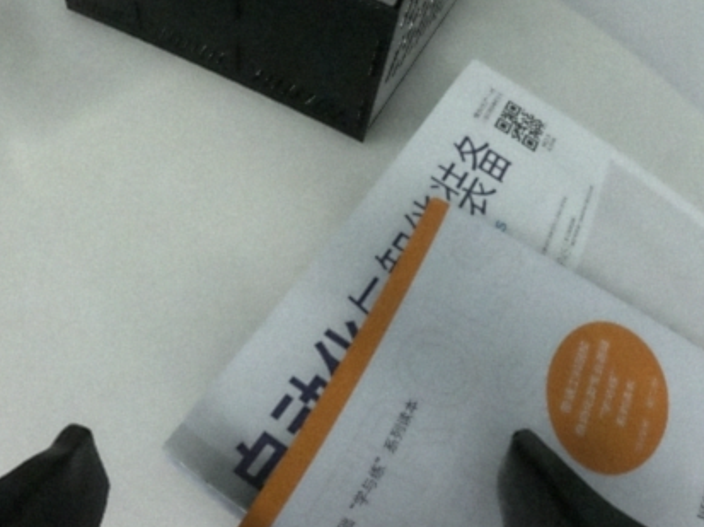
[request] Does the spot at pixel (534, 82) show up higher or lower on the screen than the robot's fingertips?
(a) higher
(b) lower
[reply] a
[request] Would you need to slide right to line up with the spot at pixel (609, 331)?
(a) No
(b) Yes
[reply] b
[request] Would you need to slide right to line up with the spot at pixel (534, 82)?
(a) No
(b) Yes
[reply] b
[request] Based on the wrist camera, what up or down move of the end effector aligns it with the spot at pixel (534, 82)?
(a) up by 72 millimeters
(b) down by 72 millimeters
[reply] a
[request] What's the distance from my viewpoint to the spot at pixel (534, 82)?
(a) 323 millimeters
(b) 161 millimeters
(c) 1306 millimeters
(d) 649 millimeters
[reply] a
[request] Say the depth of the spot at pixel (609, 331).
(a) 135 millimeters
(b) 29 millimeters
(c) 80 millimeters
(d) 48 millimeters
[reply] a
